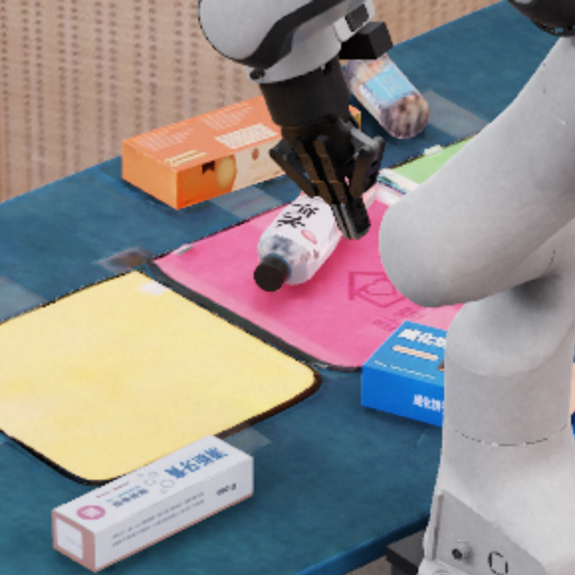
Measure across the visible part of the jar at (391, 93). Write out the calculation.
Actual size ≈ 5.2 cm
Edges: (370, 113), (408, 80)
Size in pixels = √((408 - 370)² + (113 - 80)²) = 50 px
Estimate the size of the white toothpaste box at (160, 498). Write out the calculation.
Actual size ≈ 19.9 cm
Edges: (57, 549), (247, 456)
Size in pixels = √((247 - 57)² + (549 - 456)²) = 212 px
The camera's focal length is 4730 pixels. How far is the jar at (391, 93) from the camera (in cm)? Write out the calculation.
Depth = focal length · actual size / size in pixels = 4730 · 5.2 / 50 = 491.9 cm
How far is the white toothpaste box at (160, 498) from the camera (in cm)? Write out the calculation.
Depth = focal length · actual size / size in pixels = 4730 · 19.9 / 212 = 444.0 cm
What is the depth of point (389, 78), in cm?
486.5
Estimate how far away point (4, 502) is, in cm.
426.5
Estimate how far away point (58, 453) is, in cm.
433.2
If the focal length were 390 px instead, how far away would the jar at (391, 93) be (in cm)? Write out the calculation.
Depth = focal length · actual size / size in pixels = 390 · 5.2 / 50 = 40.6 cm
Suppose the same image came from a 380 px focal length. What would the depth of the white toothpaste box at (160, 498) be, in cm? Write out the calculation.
Depth = focal length · actual size / size in pixels = 380 · 19.9 / 212 = 35.7 cm
